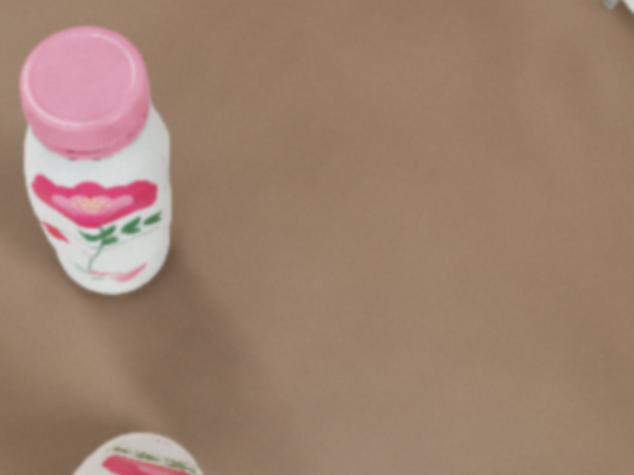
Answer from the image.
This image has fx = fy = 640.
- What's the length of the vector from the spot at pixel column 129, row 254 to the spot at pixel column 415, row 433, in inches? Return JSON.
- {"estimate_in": 8}
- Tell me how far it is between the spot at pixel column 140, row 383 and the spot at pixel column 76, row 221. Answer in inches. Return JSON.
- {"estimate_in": 6}
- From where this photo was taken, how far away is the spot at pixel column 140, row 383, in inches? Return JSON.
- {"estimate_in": 14}
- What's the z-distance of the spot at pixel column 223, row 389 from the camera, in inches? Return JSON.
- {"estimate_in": 14}
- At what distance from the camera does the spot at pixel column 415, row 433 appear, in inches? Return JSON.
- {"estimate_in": 15}
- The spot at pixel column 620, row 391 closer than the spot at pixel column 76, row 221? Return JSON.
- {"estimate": false}
